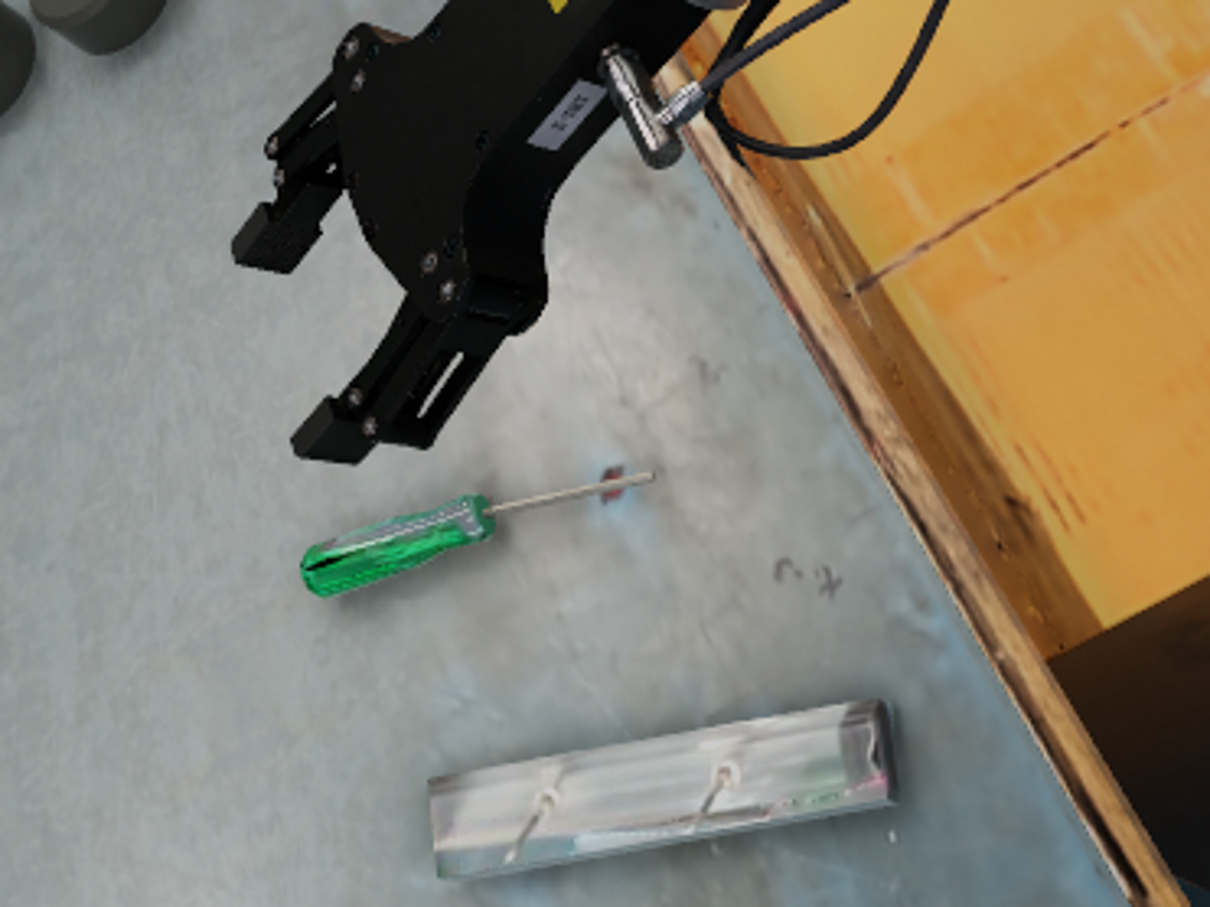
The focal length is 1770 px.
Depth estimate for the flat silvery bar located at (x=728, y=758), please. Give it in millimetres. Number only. 564
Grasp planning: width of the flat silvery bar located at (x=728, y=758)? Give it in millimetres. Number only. 34
